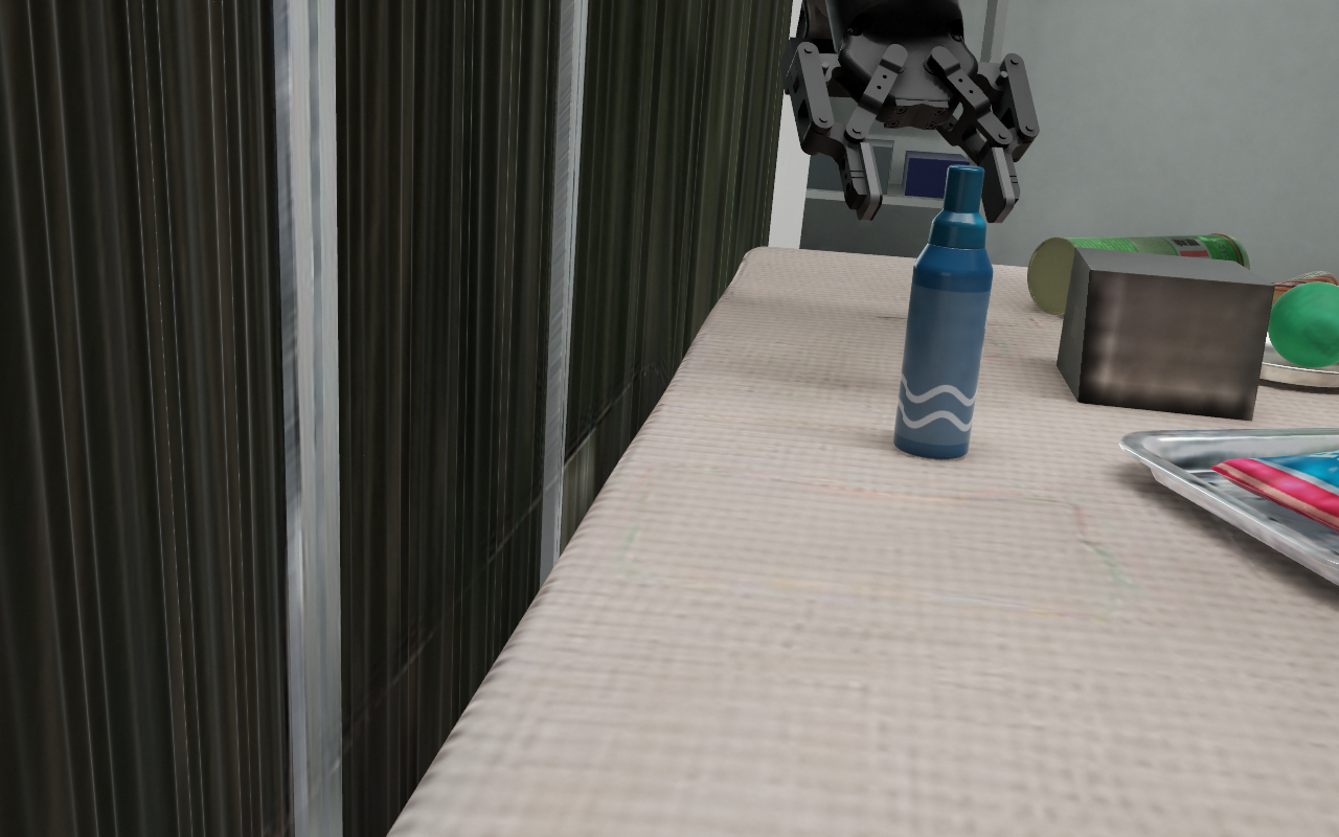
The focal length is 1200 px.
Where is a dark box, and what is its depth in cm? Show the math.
Position in the image: (1187, 324)
Edge pixels: (1062, 322), (1265, 343)
Size in pixels = sqrt((1265 - 1062)^2 + (343 - 322)^2) = 204 px
Actual size: about 13.2 cm
Depth = focal length * actual size / size in pixels = 1200 * 13.2 / 204 = 77.6 cm
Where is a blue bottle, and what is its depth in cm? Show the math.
Position in the image: (936, 281)
Edge pixels: (929, 458), (956, 248)
Size in pixels = sqrt((956 - 929)^2 + (458 - 248)^2) = 212 px
Actual size: about 10.9 cm
Depth = focal length * actual size / size in pixels = 1200 * 10.9 / 212 = 61.7 cm
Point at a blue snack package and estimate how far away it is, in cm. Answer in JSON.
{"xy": [1310, 478], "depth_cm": 56.3}
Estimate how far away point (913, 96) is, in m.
0.67
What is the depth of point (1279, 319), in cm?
86.0
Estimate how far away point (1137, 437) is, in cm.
61.9
